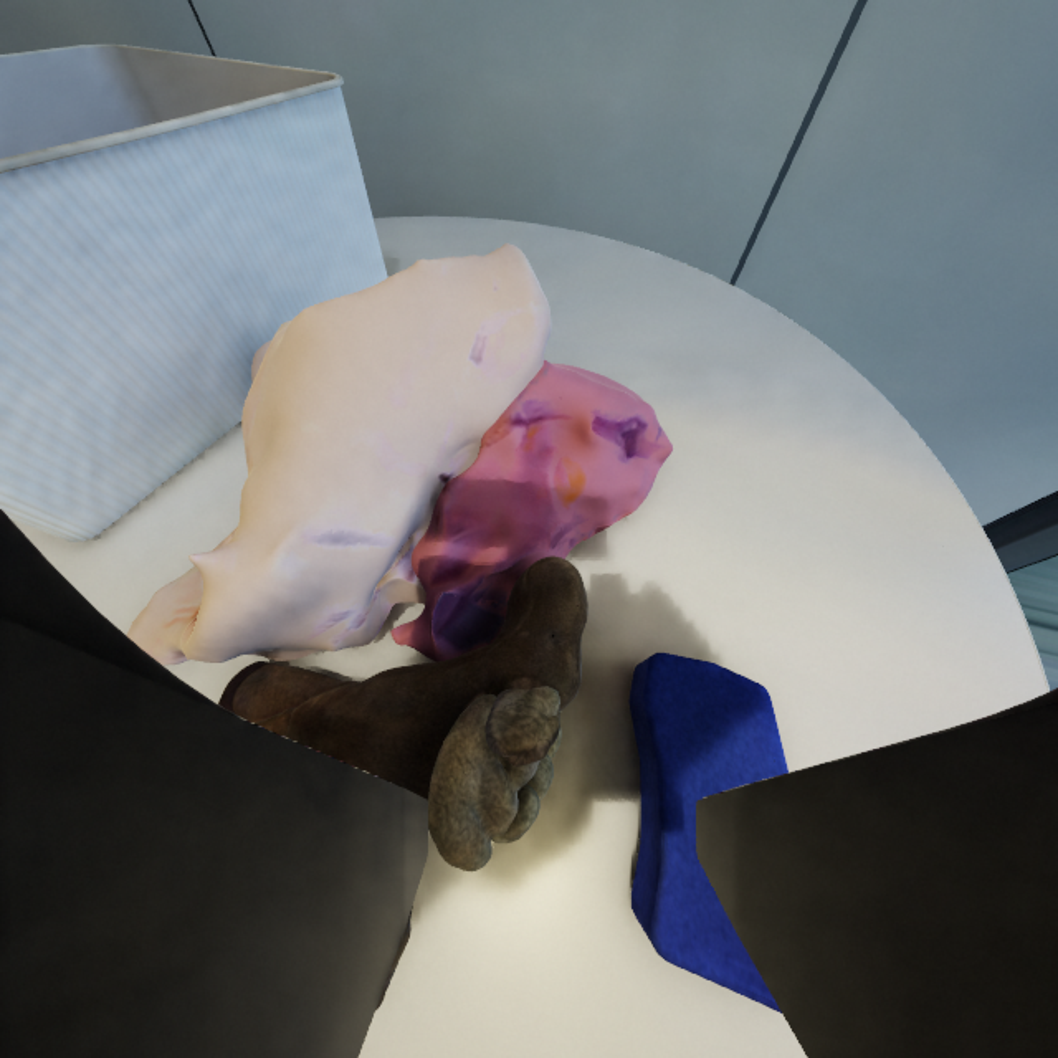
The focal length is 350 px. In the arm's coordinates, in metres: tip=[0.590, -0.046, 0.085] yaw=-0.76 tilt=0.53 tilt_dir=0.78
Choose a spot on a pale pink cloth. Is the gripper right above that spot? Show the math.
Pale pink cloth: pixel (361, 387)
Where the gripper would land: (543, 785)
Error right in the picture ~ -0.086 m
Error up in the picture ~ 0.156 m
Picture right, in the arm's axes = (cos(yaw), sin(yaw)) = (cos(-0.76), sin(-0.76)) = (0.725, -0.689)
Picture up, in the arm's axes = (-sin(yaw), cos(yaw)) = (0.689, 0.725)
Move = error right * picture right + error up * picture up = -0.086 * (0.725, -0.689) + 0.156 * (0.689, 0.725) = (0.045, 0.172) m
Goal = tip + move = (0.590, -0.046) + (0.045, 0.172) = (0.635, 0.126) m
Length of the move = sqrt(0.045**2 + 0.172**2) = 0.178 m
Lined up (within 0.02 m)? 0.178 >= 0.02, so no
